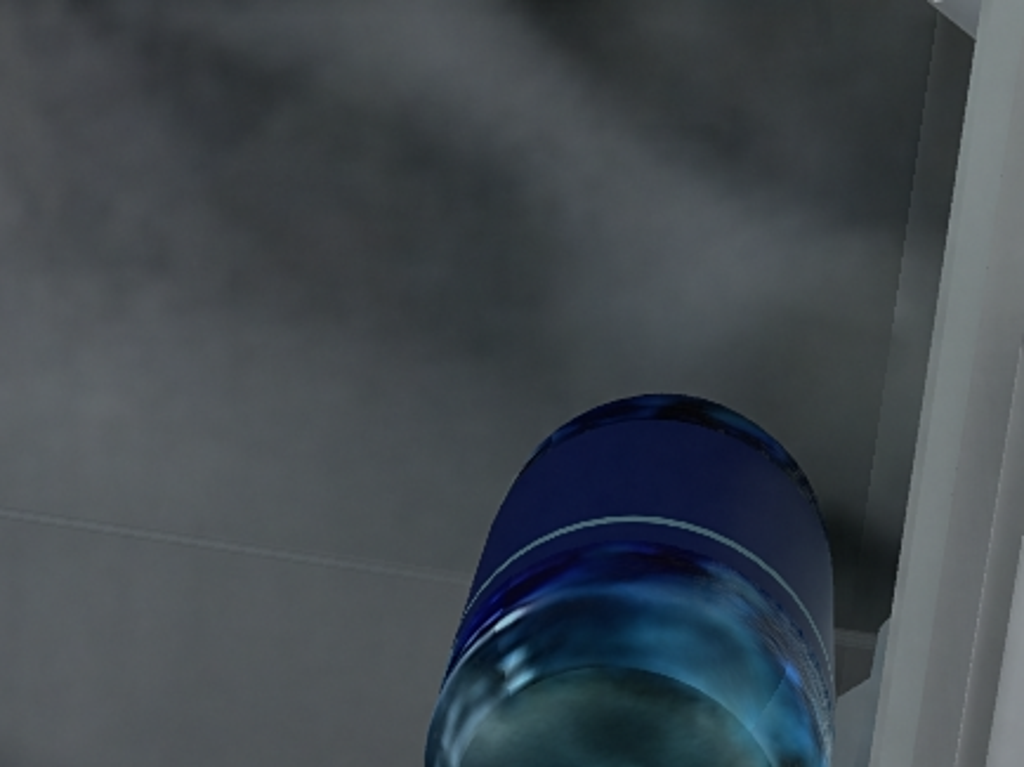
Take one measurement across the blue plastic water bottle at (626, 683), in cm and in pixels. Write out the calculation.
Physical size ≈ 7.0 cm
Endpoints: (443, 671), (835, 698)
Size in the image = √((835 − 443)² + (698 − 671)²) = 393 px
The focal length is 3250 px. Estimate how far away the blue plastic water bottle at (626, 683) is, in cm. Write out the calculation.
Distance = focal length × physical size ÷ size in the image = 3250 × 7.0 ÷ 393 = 57.9 cm
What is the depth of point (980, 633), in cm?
28.0
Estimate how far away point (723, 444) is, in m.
0.637
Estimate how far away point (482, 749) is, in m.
0.543
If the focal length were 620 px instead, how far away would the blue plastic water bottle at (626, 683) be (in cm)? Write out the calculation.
Distance = focal length × physical size ÷ size in the image = 620 × 7.0 ÷ 393 = 11.0 cm
